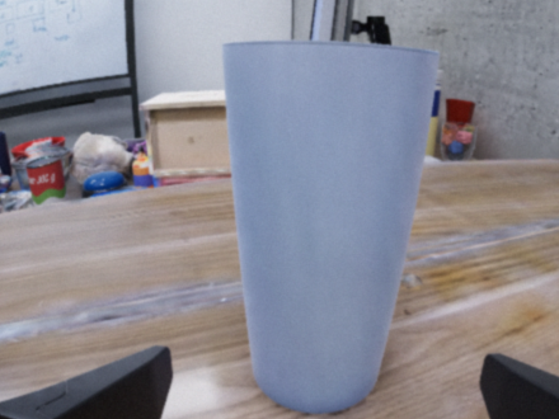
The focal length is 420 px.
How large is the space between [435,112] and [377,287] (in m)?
0.90

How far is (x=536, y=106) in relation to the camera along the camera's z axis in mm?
836

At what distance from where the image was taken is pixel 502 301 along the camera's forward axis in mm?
283

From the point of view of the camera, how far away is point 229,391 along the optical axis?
0.21m

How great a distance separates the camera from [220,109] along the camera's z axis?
58.7 cm

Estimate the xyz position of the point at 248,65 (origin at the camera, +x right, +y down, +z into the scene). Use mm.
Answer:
(-11, -49, 137)

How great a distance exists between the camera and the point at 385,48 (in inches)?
4.85

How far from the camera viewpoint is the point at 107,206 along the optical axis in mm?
467

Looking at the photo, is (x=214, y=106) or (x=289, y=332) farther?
(x=214, y=106)

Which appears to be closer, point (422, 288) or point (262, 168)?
point (262, 168)

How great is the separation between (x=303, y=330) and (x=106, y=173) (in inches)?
25.59

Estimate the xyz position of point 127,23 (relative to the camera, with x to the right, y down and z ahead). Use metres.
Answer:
(-0.685, -0.856, 1.711)

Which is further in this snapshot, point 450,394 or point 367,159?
point 450,394

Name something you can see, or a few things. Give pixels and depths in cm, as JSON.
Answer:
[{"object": "tall bluish cup", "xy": [325, 112], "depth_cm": 13.1}]

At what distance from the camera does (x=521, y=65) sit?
0.86m

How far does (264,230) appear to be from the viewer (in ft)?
0.52

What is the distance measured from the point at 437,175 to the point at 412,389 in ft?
1.41

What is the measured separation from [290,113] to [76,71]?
193.3 cm
